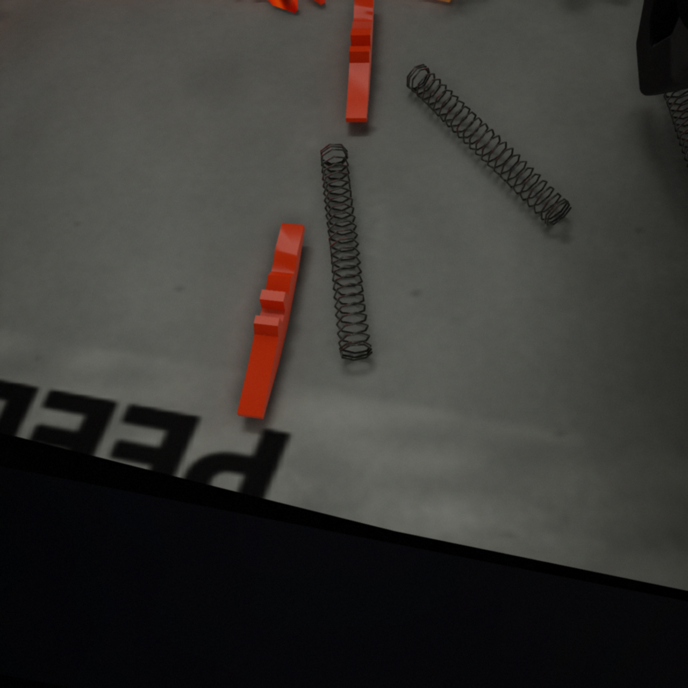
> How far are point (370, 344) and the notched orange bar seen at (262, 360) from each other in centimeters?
2.4
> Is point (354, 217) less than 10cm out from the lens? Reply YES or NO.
NO
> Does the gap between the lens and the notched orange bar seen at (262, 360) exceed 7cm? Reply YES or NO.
YES
